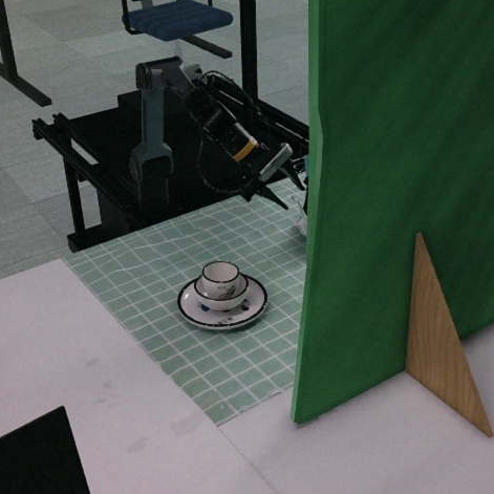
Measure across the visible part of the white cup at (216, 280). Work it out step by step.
Real size ≈ 7.4 cm
Edge pixels: (202, 280), (239, 280)
Apparent size = 239 − 202 = 37 px
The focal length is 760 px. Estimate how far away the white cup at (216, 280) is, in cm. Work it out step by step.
Depth = focal length × real size ÷ apparent size = 760 × 7.4 ÷ 37 = 152.0 cm
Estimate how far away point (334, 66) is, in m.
1.02
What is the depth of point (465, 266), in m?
1.39
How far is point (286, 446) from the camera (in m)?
1.27
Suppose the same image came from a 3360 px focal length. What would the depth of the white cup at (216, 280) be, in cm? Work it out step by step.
Depth = focal length × real size ÷ apparent size = 3360 × 7.4 ÷ 37 = 672.0 cm
